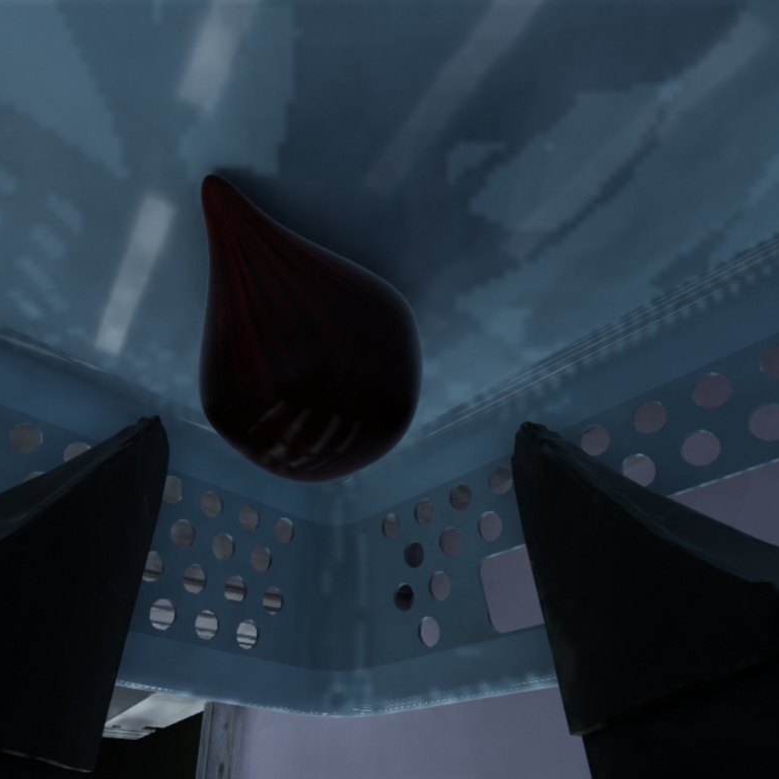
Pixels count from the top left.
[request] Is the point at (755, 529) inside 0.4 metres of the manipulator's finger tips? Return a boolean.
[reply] true
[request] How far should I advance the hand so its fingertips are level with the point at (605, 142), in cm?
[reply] 2.9 centimetres
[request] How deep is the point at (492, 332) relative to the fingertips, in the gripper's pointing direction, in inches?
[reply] 1.1 inches
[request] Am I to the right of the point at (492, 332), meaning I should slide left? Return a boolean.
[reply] false
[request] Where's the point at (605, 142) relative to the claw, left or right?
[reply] right
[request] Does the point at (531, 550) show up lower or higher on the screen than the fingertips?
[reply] lower
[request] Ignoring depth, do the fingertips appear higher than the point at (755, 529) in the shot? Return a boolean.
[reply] true
